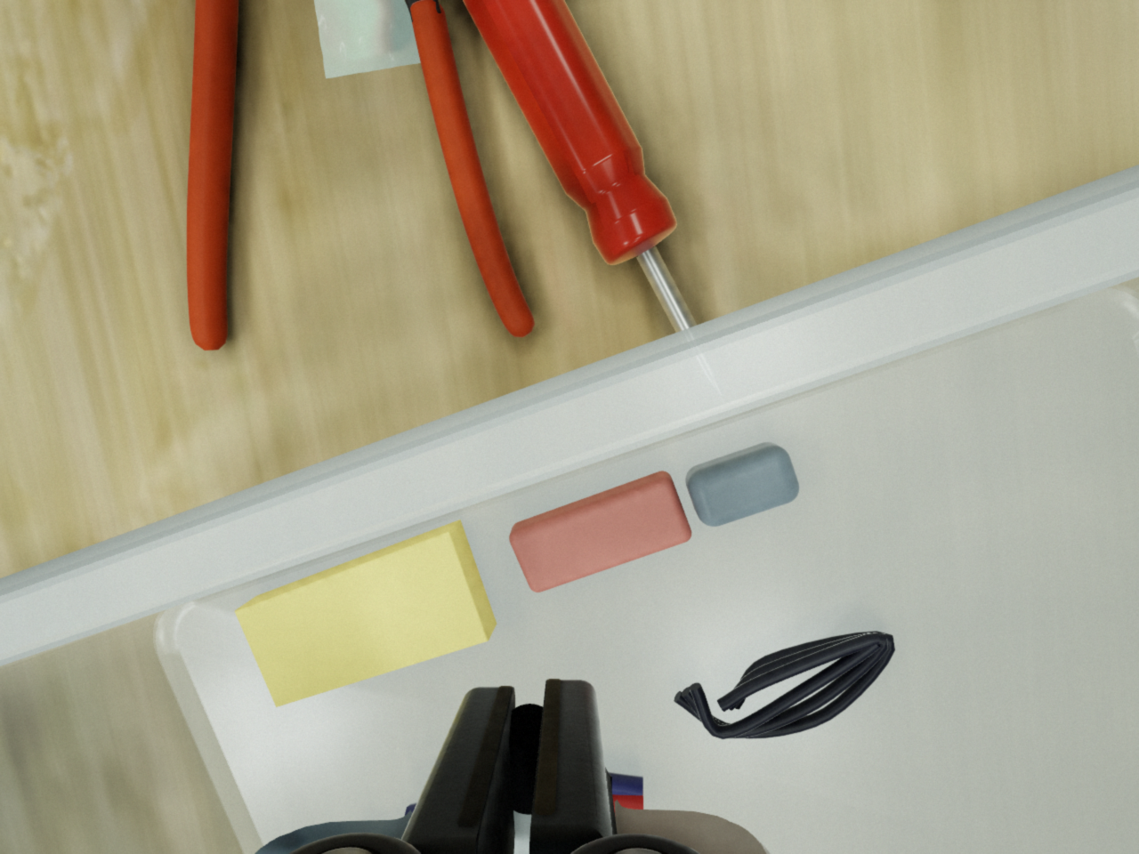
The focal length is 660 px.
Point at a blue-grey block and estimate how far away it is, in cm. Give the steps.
Pixel: (713, 491)
Opposite edges: (691, 500), (793, 466)
Size in pixels = sqrt((793 - 691)^2 + (500 - 466)^2) = 108 px
Actual size: about 3.1 cm
Depth = focal length * actual size / size in pixels = 660 * 3.1 / 108 = 18.9 cm
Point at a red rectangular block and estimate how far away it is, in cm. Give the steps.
Pixel: (617, 527)
Opposite edges: (518, 562), (681, 503)
Size in pixels = sqrt((681 - 518)^2 + (562 - 503)^2) = 173 px
Actual size: about 5.3 cm
Depth = focal length * actual size / size in pixels = 660 * 5.3 / 173 = 20.2 cm
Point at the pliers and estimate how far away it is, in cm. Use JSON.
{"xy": [205, 138], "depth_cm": 19.9}
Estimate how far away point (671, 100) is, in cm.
19.7
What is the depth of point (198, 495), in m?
0.23
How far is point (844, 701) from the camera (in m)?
0.21
